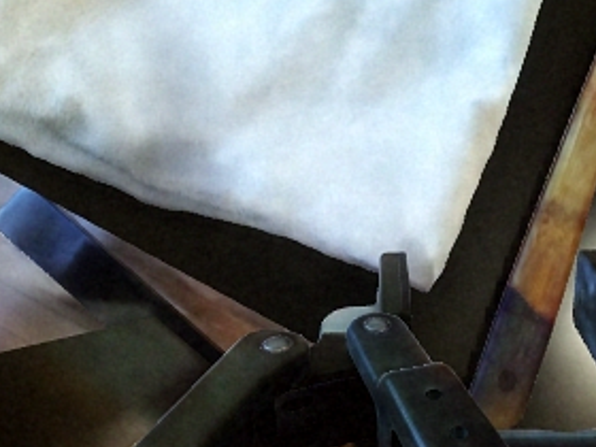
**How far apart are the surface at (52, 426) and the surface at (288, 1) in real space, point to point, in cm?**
38.4 cm

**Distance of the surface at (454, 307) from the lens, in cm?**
26.1 cm

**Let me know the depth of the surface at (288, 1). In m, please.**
0.262 m

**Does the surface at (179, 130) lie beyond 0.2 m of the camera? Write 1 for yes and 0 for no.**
1

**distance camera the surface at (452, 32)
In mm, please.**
258 mm

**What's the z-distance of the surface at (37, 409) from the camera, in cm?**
51.8 cm

